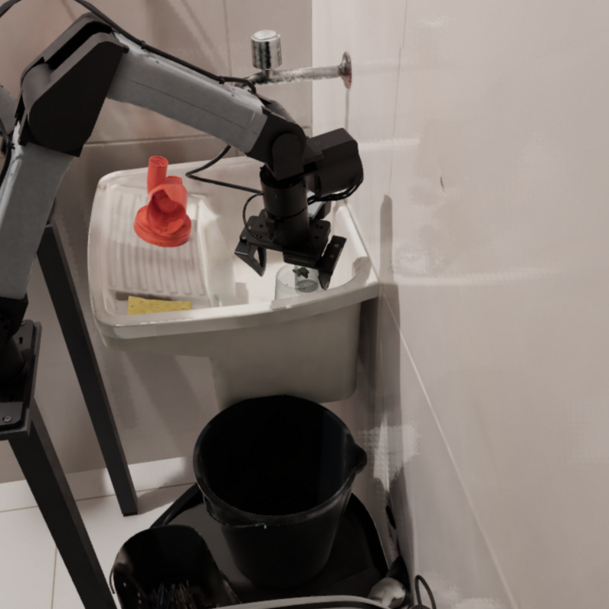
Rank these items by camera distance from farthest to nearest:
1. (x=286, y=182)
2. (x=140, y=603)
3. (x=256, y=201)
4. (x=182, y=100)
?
1. (x=256, y=201)
2. (x=140, y=603)
3. (x=286, y=182)
4. (x=182, y=100)

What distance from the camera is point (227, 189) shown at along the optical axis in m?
1.453

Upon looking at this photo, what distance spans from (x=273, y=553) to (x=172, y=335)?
0.378 m

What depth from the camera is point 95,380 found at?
1556 millimetres

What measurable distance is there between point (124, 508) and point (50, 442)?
34.30 inches

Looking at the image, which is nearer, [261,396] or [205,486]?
[205,486]

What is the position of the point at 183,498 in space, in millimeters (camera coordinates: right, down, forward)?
(-231, 368, 1340)

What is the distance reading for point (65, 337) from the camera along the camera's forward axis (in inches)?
57.84

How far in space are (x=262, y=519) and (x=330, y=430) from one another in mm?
228

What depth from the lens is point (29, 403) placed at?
899 mm

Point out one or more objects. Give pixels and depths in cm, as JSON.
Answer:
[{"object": "chrome wall tap", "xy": [337, 70], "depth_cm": 110.9}, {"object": "chrome tap handle", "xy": [263, 43], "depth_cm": 105.1}, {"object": "black bucket", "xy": [290, 518], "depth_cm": 102.0}]

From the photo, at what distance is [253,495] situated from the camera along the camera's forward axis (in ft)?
4.320

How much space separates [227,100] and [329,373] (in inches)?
21.20

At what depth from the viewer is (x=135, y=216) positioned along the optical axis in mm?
1346

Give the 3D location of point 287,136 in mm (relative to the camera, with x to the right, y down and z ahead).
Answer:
(-20, -191, 848)

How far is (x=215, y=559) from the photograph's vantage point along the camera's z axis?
125.6 cm

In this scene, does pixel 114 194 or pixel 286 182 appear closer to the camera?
pixel 286 182

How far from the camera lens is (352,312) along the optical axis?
1.132 meters
